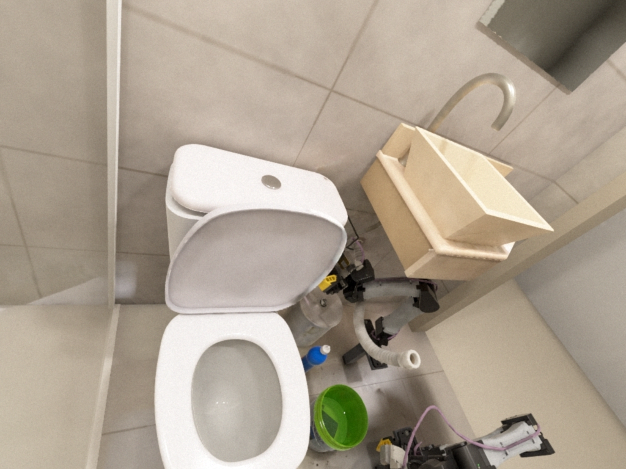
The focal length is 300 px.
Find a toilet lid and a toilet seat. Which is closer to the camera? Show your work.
Toilet lid: pixel (218, 258), depth ≈ 63.7 cm
Toilet seat: pixel (176, 348), depth ≈ 71.8 cm
Depths: 63.7 < 71.8
Closer to the camera: toilet lid
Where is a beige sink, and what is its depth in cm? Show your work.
Pixel: (428, 185)
Endpoints: (431, 122), (500, 261)
Size in the image = √((500 − 431)² + (261 − 122)²) = 155 px
Actual size ≈ 39.2 cm
Distance = focal length × actual size ÷ size in the image = 300 × 39.2 ÷ 155 = 75.9 cm
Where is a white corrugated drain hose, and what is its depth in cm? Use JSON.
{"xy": [403, 359], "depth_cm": 79.5}
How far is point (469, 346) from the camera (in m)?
1.840
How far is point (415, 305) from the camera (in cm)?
99.9
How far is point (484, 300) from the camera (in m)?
2.263
